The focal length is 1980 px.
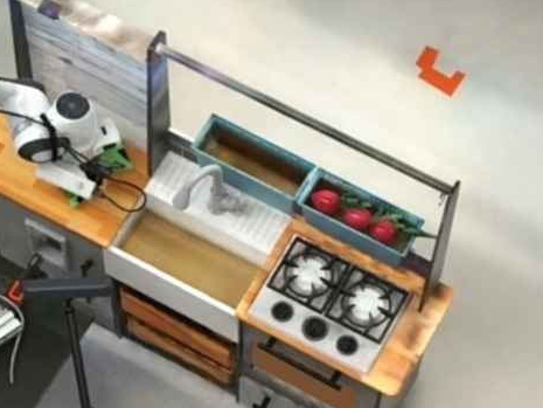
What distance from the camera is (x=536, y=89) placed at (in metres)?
5.239

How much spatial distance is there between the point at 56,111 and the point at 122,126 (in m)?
0.389

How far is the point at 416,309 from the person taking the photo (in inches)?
170.59

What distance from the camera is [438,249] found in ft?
13.402

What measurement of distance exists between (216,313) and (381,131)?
3.259 feet

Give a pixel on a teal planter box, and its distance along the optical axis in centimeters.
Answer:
(259, 180), 434.5 centimeters

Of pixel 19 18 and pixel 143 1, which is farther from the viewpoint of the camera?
pixel 143 1

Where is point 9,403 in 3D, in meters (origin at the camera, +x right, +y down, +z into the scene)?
(-0.537, 0.410, 4.055)

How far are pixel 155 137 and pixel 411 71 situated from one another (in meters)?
1.128

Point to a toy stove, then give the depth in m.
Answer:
(360,317), 4.300 m

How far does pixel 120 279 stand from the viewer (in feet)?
14.803

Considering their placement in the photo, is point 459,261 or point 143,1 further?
point 143,1

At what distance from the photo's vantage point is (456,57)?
17.310 ft

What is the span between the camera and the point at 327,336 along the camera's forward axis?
14.061 feet

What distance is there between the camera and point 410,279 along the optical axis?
4.363m

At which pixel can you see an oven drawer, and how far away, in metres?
(267, 405), 4.711 metres

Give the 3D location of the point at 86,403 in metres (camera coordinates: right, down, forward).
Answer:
(-0.361, 0.391, 3.871)

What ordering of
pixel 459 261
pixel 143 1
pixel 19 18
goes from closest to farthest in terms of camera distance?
pixel 19 18 < pixel 459 261 < pixel 143 1

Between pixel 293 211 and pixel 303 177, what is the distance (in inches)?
3.24

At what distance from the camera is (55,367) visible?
409.3cm
